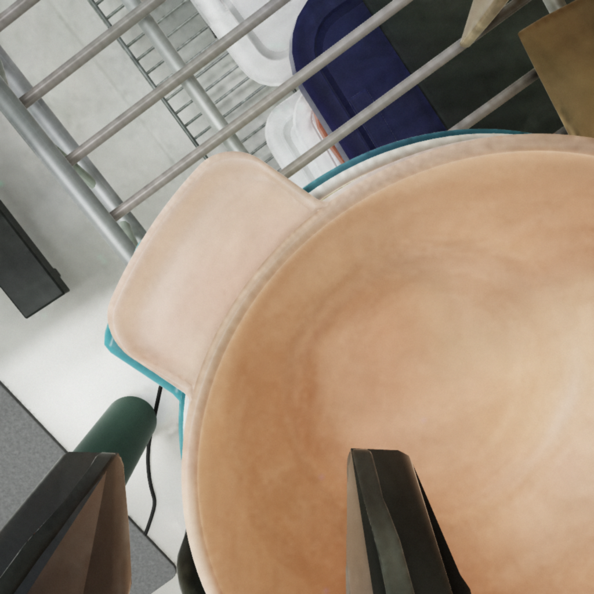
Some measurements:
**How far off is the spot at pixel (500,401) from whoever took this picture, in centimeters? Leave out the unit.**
14.8

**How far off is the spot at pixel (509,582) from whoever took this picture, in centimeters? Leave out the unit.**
13.8

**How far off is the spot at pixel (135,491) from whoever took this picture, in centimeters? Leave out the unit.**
98.7

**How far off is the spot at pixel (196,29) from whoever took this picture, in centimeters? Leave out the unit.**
82.6

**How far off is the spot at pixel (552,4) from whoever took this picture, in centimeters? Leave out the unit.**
16.1

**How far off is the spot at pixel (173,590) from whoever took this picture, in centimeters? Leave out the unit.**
103.6

